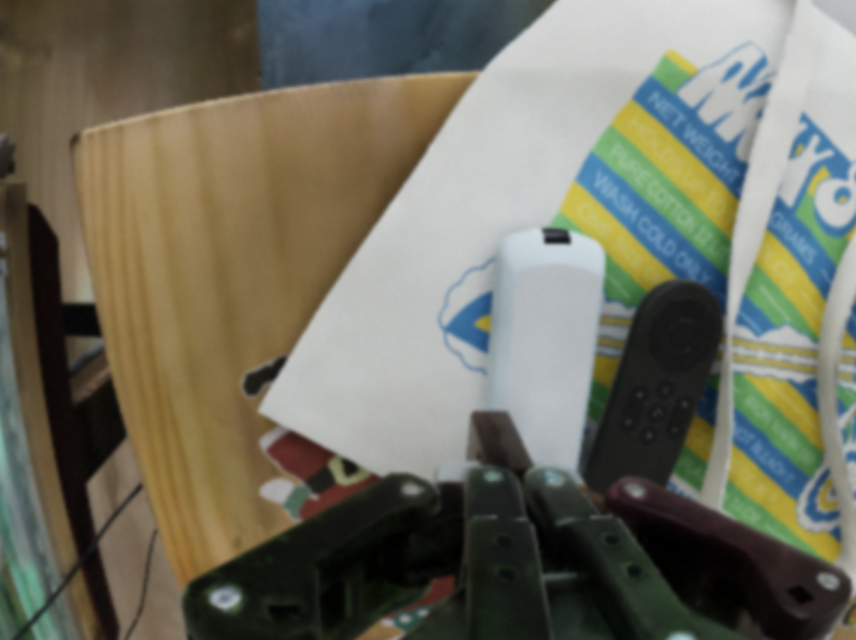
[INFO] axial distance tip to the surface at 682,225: 5 centimetres
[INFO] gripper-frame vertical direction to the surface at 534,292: up
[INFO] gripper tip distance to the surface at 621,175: 11 centimetres
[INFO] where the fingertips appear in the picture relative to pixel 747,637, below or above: above
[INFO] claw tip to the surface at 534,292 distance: 5 centimetres
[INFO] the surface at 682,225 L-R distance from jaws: right 8 centimetres
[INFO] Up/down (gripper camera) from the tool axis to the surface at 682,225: up
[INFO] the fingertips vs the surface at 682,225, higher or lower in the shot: lower
